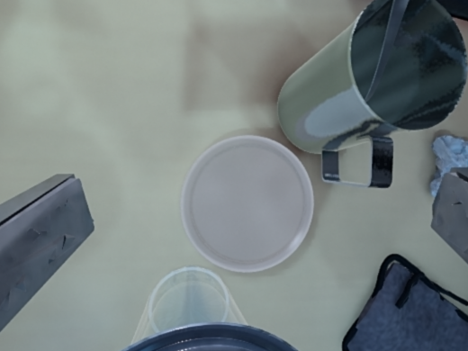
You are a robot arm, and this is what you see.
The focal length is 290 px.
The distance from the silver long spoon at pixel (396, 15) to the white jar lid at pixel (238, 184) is 13 cm.
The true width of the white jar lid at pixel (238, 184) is 10 cm.
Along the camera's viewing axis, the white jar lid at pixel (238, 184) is 20 cm out.
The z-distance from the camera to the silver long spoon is 13 cm.
